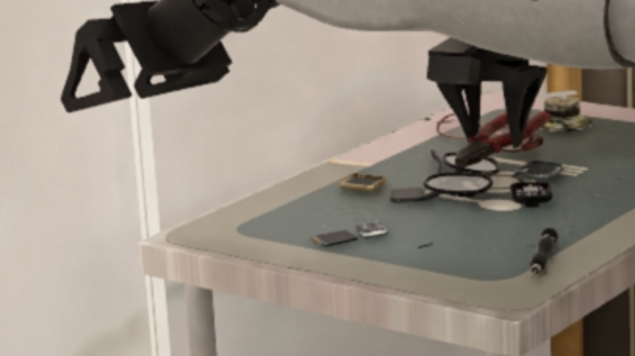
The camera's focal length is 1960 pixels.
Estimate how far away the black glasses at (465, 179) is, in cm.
199.2
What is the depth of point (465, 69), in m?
1.801
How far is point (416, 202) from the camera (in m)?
1.945
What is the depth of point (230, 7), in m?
1.553
